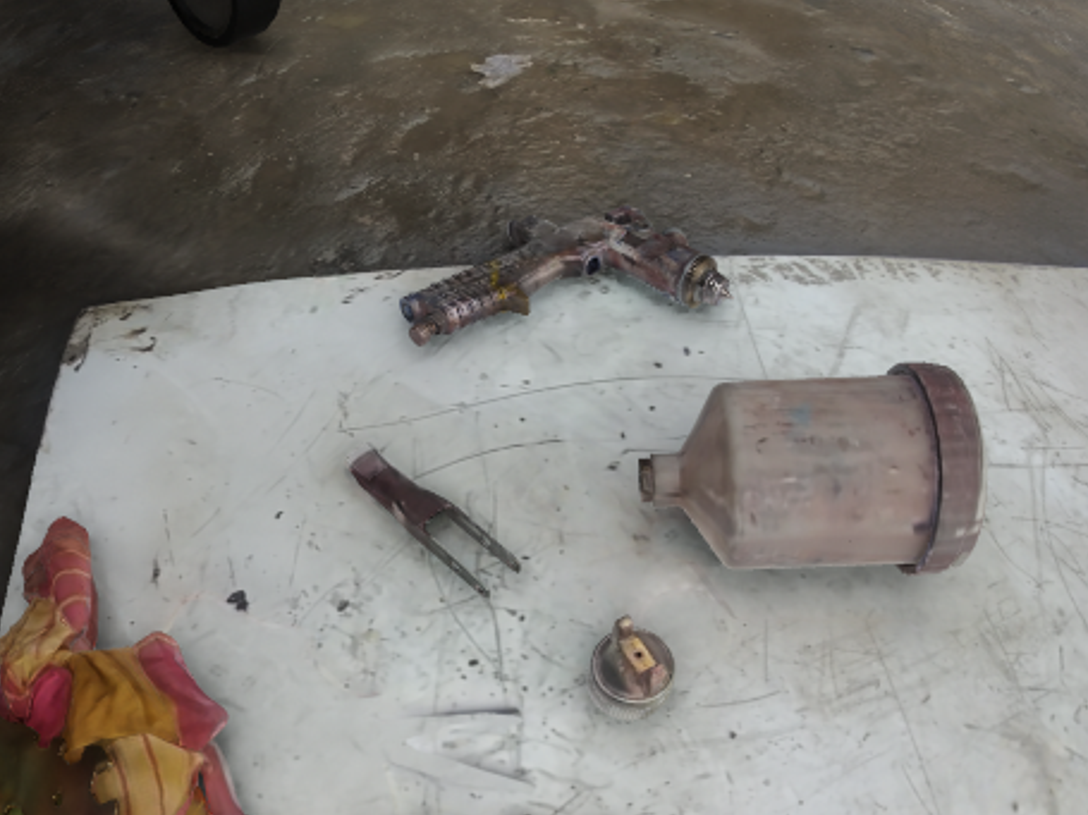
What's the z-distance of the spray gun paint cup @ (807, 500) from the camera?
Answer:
36.2 cm.
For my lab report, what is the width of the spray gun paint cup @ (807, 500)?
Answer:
7.9 cm.
